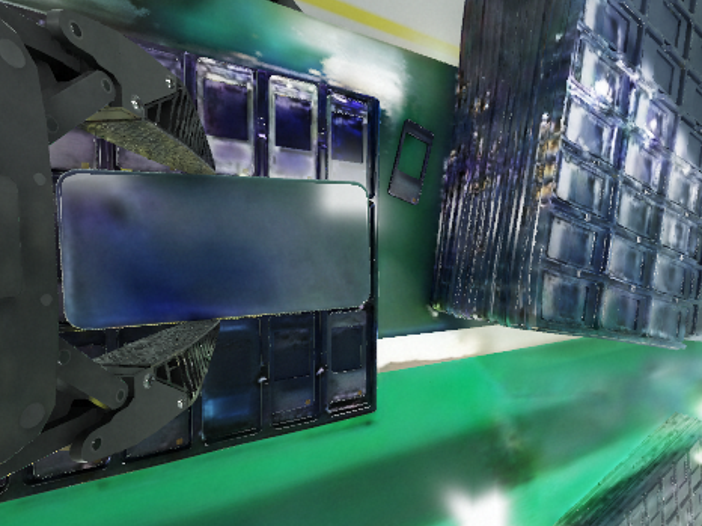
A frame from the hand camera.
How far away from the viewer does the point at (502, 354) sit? About 57.6cm
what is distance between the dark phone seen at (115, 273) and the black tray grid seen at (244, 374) About 21.6cm
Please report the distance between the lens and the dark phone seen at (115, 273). About 16.3cm
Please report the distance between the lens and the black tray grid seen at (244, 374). About 34.7cm
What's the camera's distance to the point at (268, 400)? About 35.3cm
